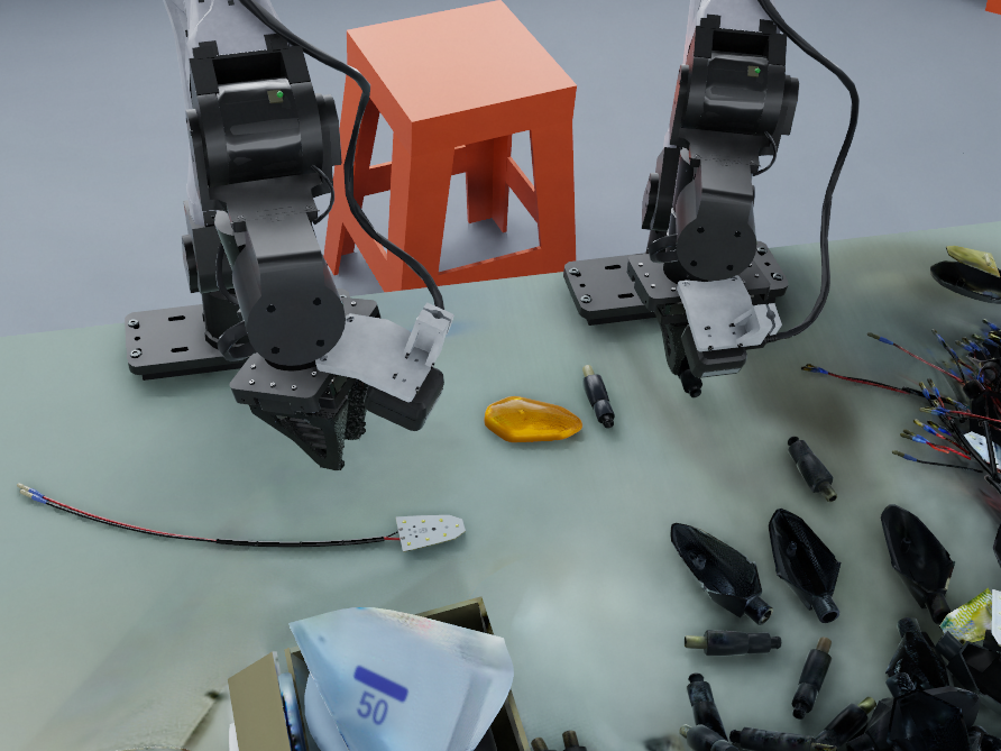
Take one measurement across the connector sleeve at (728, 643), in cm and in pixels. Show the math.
True size ≈ 7.0 cm
Edges: (684, 643), (781, 643)
Apparent size = 781 − 684 = 97 px
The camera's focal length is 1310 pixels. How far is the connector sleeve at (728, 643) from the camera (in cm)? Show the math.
Distance from the camera = focal length × true size ÷ apparent size = 1310 × 7.0 ÷ 97 = 94.5 cm
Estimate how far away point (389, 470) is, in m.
1.062
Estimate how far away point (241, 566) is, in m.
0.993
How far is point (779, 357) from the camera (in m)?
1.167
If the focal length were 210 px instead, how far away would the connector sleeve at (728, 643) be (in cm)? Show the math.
Distance from the camera = focal length × true size ÷ apparent size = 210 × 7.0 ÷ 97 = 15.2 cm
